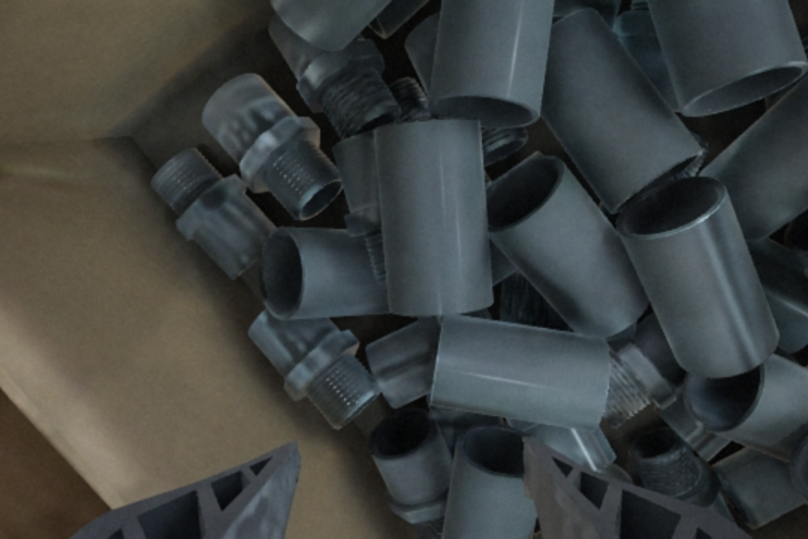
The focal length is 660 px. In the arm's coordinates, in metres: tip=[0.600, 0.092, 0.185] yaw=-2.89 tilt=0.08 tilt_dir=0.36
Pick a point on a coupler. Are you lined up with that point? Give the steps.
Coupler: at (555, 229)
Where the gripper would land: (437, 324)
Error right in the picture ≈ 0.032 m
Error up in the picture ≈ 0.036 m
Picture right, in the arm's axes = (cos(yaw), sin(yaw)) = (cos(-2.89), sin(-2.89)) = (-0.969, -0.249)
Picture up, in the arm's axes = (-sin(yaw), cos(yaw)) = (0.249, -0.969)
Move = error right · picture right + error up · picture up = 0.032 · (-0.969, -0.249) + 0.036 · (0.249, -0.969) = (-0.022, -0.043) m
New position = tip + move = (0.600, 0.092) + (-0.022, -0.043) = (0.578, 0.049) m
Length of the move = √((-0.022)² + (-0.043)²) = 0.048 m
Lined up (within 0.02 m)? 0.048 ≥ 0.02, so no
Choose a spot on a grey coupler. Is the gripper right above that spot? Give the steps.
Grey coupler: at (537, 364)
Where the gripper would land: (437, 324)
Error right in the picture ≈ 0.029 m
Error up in the picture ≈ -0.003 m
Picture right, in the arm's axes = (cos(yaw), sin(yaw)) = (cos(-2.89), sin(-2.89)) = (-0.969, -0.249)
Picture up, in the arm's axes = (-sin(yaw), cos(yaw)) = (0.249, -0.969)
Move = error right · picture right + error up · picture up = 0.029 · (-0.969, -0.249) + (-0.003) · (0.249, -0.969) = (-0.029, -0.004) m
New position = tip + move = (0.600, 0.092) + (-0.029, -0.004) = (0.571, 0.088) m
Length of the move = √((-0.029)² + (-0.004)²) = 0.029 m
Lined up (within 0.02 m)? 0.029 ≥ 0.02, so no
